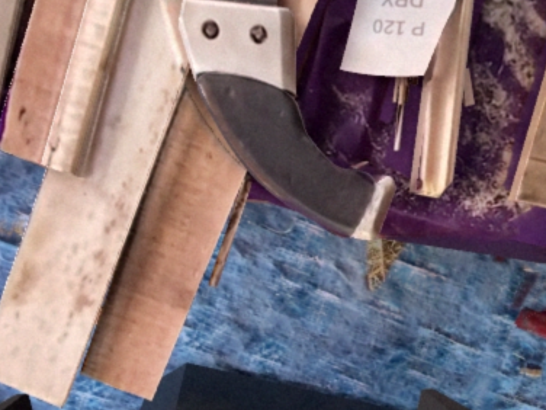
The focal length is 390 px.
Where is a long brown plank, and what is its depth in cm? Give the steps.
Position in the image: (192, 191)
Edge pixels: (133, 221), (227, 256)
Size in the image = √((227 - 133)² + (256 - 221)²) = 100 px
Actual size ≈ 6.3 cm
Depth = focal length · actual size / size in the image = 390 · 6.3 / 100 = 24.6 cm
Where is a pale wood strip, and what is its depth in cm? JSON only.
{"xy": [436, 134], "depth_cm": 25.1}
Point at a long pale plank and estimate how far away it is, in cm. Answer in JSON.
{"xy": [39, 342], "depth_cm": 24.0}
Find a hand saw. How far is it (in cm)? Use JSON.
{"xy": [263, 125], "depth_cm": 22.6}
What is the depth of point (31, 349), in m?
0.240
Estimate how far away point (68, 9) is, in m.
0.224
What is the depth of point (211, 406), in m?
0.651
